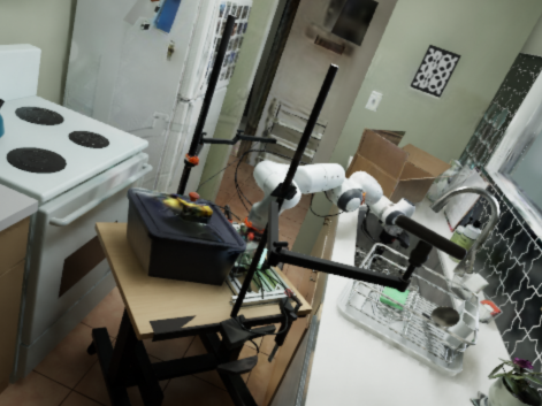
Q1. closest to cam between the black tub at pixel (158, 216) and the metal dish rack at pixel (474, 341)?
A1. The metal dish rack sits closer.

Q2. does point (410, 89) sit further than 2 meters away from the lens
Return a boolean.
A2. true

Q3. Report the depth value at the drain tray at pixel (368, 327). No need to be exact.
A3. Roughly 1.4 meters from the viewpoint.

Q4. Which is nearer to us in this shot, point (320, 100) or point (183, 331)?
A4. point (320, 100)

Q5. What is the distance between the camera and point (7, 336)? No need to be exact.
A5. Roughly 1.6 meters.

